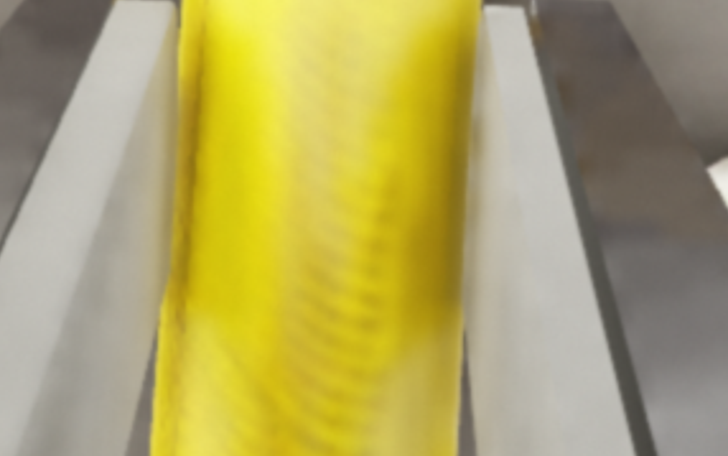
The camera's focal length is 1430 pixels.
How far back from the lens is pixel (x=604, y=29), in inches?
Approx. 2.8 in.
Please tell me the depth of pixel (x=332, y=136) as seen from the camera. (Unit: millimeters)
Approx. 71 mm.
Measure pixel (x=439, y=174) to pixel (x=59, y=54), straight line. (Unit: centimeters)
Approx. 2.1 cm.
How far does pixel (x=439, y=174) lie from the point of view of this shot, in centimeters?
Approx. 7.4 cm.
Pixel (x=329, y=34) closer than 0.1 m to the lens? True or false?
True.
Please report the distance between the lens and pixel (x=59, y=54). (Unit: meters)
Approx. 0.065 m.
